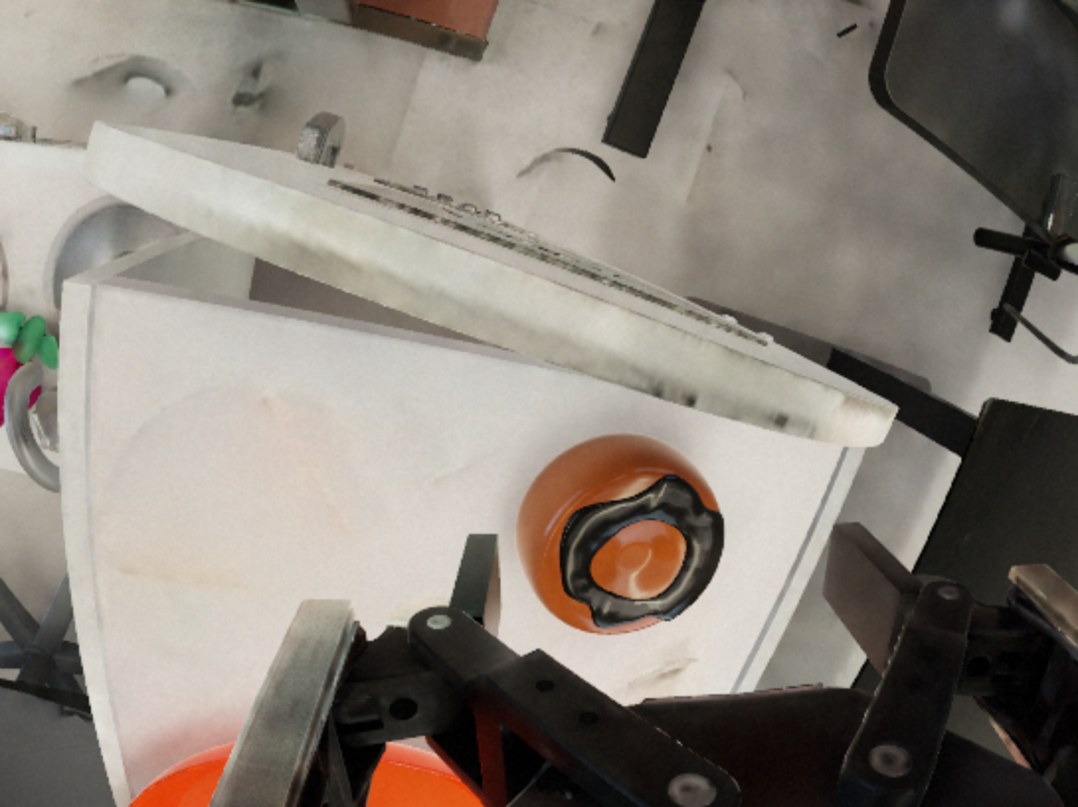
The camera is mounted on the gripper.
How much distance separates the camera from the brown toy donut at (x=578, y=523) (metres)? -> Roughly 0.168 metres from the viewpoint.
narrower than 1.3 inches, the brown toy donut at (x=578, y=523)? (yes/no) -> No.
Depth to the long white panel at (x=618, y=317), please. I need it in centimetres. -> The depth is 12.4 centimetres.
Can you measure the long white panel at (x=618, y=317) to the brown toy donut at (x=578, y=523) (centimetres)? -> Looks like 6.4 centimetres.
